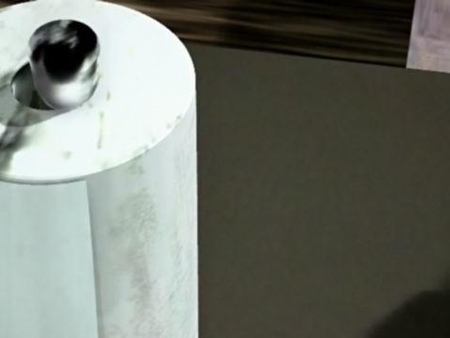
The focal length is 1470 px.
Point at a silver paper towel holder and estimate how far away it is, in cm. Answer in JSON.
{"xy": [50, 51], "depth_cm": 70.5}
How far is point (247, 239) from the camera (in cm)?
107.1
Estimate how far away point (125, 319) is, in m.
0.78
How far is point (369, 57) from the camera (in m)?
2.60
